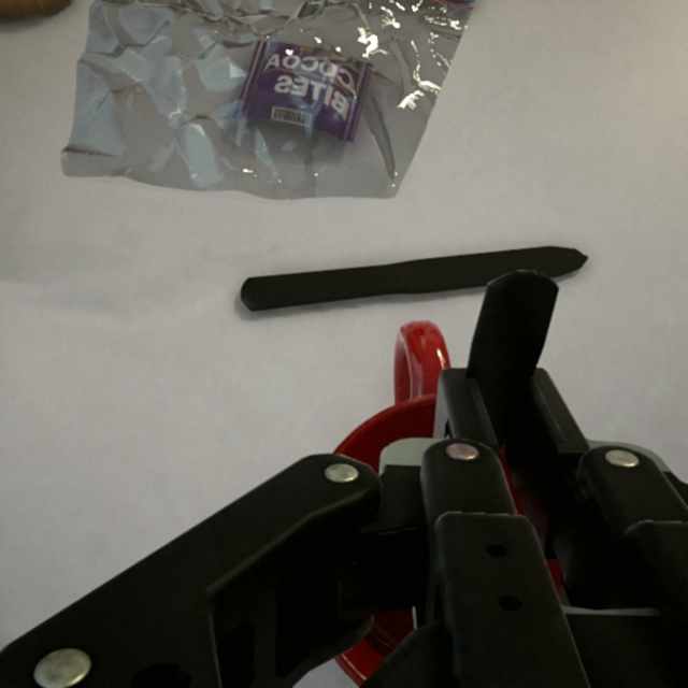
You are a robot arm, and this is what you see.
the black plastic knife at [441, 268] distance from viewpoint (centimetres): 35.6
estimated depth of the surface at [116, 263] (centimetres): 35.7
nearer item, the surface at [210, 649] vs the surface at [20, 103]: surface at [210, 649]
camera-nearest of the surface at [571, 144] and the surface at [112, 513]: surface at [112, 513]
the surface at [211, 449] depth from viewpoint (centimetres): 32.7
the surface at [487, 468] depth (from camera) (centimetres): 11.6
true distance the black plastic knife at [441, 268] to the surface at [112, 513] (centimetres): 17.3
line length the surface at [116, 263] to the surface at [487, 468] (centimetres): 27.5
